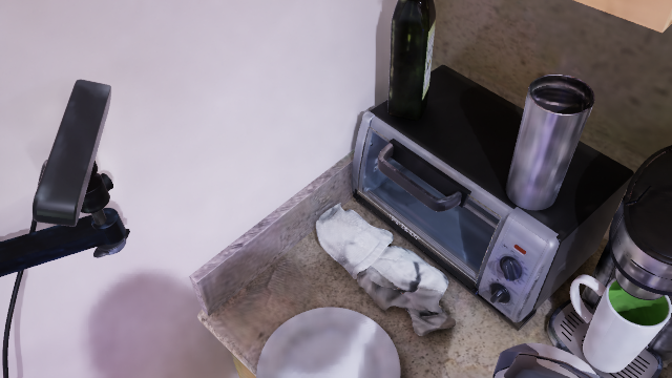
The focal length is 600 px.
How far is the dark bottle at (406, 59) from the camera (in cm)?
92.9
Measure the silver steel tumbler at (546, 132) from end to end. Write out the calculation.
Real size ≈ 19.5 cm
Opposite edges: (517, 205), (569, 75)
Size in the image = √((569 - 517)² + (205 - 75)²) = 140 px
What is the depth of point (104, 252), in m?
0.610
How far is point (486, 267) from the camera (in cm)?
92.5
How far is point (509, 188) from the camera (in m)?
0.863
